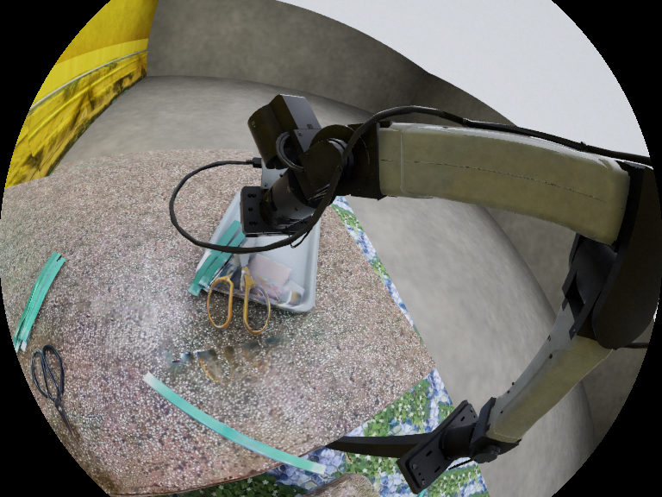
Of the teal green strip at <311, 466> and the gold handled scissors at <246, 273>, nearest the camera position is the teal green strip.
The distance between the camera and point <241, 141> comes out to 175.6 cm.
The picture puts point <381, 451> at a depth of 38.3 cm.
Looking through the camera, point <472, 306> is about 156.4 cm away.
